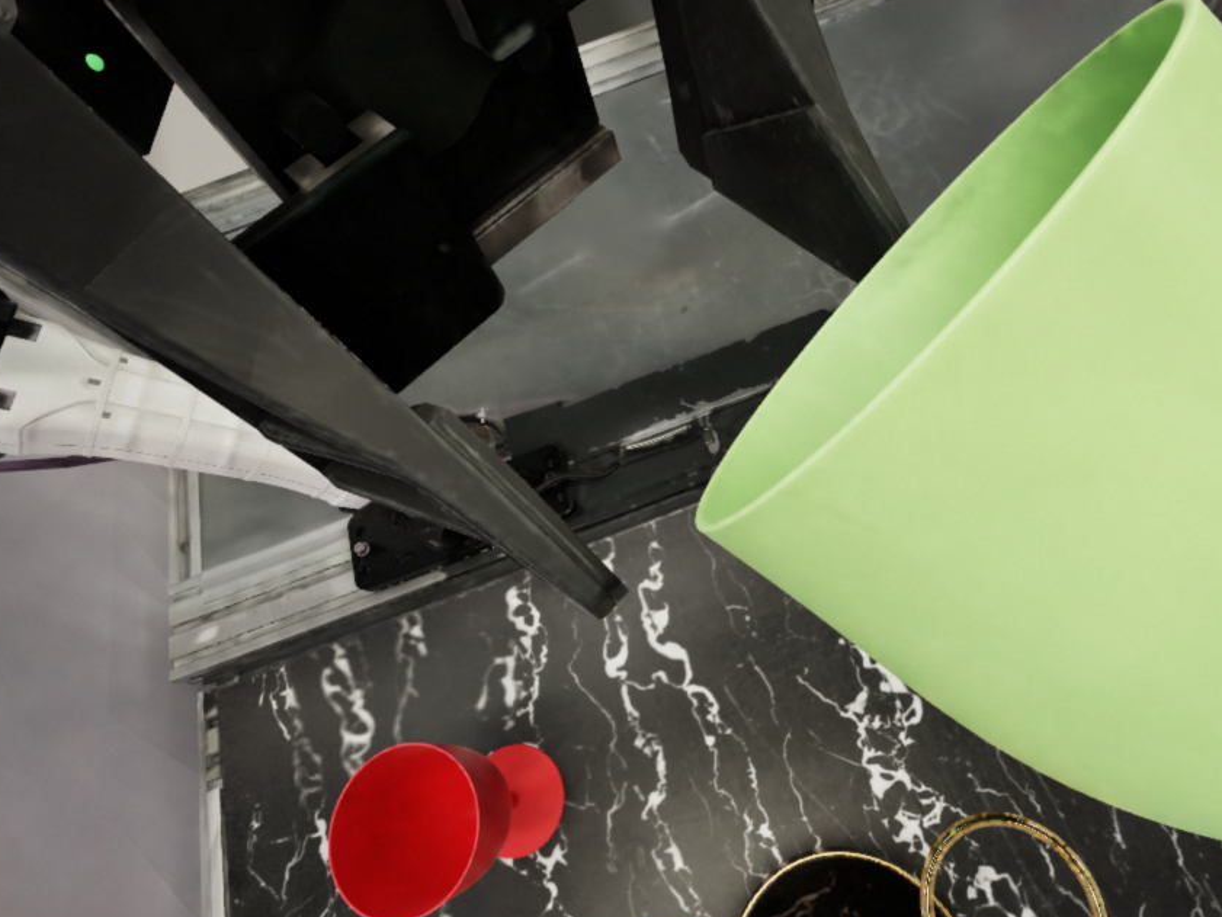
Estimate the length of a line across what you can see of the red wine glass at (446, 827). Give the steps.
Real size ≈ 8.3 cm
Endpoints: (398, 745), (477, 879)
Size in the image = √((477 − 398)² + (879 − 745)²) = 156 px
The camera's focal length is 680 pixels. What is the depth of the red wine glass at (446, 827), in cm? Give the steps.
Depth = focal length × real size / size in the image = 680 × 8.3 / 156 = 36.2 cm
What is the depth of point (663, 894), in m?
0.469
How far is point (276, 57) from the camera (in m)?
0.124
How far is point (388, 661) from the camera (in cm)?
56.1
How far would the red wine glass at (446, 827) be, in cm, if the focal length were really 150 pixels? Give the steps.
Depth = focal length × real size / size in the image = 150 × 8.3 / 156 = 8.0 cm
